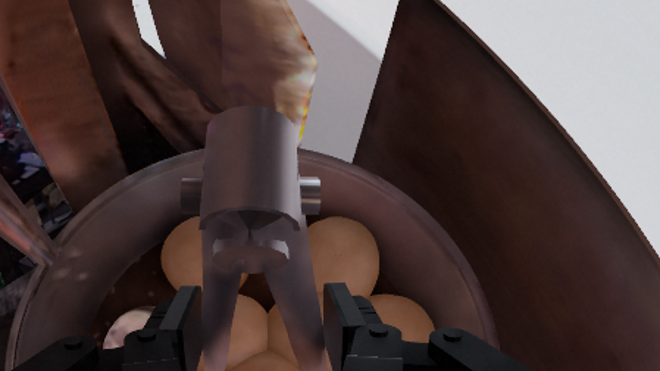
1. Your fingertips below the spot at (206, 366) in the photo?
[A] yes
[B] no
[B] no
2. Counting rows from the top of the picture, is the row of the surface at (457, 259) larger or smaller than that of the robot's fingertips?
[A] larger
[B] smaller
[B] smaller
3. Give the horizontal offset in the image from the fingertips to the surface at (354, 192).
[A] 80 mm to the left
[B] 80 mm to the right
[B] 80 mm to the right
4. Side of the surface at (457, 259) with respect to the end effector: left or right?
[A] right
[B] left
[A] right
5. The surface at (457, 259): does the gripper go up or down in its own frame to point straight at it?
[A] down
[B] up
[A] down
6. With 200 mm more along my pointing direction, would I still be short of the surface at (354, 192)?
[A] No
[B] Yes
[B] Yes
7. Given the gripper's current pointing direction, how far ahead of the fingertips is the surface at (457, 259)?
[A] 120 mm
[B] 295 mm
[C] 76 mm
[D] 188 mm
[D] 188 mm
